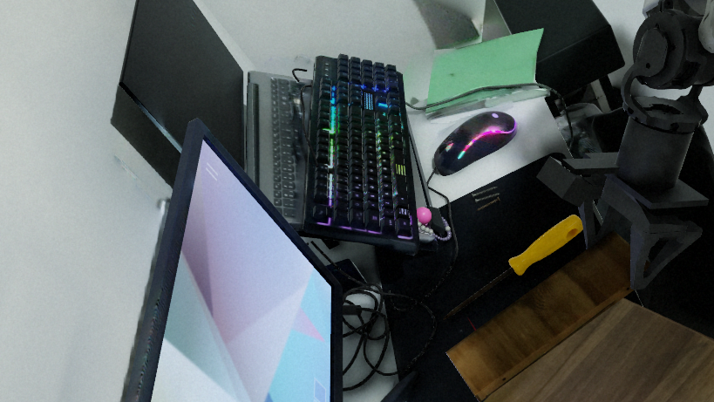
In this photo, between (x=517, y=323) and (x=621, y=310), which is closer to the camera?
(x=517, y=323)

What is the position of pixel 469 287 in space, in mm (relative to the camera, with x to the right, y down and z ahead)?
(148, 114, 1110)

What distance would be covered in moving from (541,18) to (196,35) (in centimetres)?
58.6

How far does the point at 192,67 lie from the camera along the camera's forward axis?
1.205 metres

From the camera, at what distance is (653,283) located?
1.870m

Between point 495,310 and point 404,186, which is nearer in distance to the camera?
point 495,310

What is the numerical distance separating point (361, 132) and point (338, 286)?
10.39 inches

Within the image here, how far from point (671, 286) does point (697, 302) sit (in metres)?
0.066

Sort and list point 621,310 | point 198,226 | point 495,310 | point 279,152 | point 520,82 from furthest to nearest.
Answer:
point 520,82 > point 279,152 > point 495,310 > point 621,310 > point 198,226

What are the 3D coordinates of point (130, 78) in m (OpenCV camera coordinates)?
(-0.266, -0.144, 1.006)

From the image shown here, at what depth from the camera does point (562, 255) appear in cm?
106.7

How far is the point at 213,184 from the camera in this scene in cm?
91.2

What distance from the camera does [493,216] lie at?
117.7 cm

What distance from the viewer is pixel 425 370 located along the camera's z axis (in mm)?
1052

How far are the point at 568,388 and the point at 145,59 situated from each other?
0.642 metres

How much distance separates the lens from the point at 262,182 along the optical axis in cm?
116.9

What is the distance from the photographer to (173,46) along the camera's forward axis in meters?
1.180
